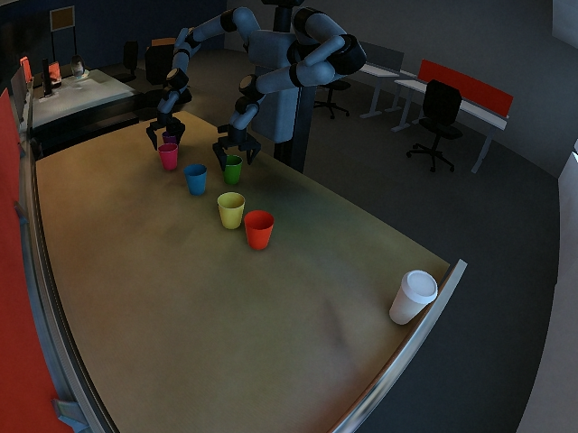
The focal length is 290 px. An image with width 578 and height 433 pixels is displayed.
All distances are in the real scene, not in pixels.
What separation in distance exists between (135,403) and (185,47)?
3.741 feet

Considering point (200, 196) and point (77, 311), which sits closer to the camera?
point (77, 311)

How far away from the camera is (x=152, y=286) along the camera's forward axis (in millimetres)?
633

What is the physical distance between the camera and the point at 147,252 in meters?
0.714

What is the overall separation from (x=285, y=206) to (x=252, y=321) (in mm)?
437

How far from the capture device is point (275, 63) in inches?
33.27

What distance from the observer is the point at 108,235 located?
0.736m

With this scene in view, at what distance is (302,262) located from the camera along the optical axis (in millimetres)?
760

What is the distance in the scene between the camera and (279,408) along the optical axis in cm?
45.8

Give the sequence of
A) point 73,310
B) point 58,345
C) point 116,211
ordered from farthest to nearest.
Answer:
point 116,211, point 73,310, point 58,345

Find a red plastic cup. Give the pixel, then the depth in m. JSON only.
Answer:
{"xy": [258, 238], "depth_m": 0.738}

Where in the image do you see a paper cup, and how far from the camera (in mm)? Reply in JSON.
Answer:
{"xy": [418, 290], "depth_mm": 559}

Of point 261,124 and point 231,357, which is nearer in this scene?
point 231,357

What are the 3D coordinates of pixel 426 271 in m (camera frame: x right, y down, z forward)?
(0.409, 0.162, 0.778)

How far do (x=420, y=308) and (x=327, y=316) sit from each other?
0.214 metres

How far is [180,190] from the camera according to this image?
37.13 inches

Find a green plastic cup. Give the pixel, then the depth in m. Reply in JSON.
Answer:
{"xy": [230, 171], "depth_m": 0.957}

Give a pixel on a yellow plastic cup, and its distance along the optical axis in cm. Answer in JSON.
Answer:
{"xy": [228, 210], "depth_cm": 76.7}

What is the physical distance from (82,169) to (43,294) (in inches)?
27.05

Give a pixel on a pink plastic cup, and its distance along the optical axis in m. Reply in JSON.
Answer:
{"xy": [168, 156], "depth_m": 0.990}

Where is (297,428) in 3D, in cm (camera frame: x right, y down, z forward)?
(1.6, 38.9, 42.9)

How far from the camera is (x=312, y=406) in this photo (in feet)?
1.529
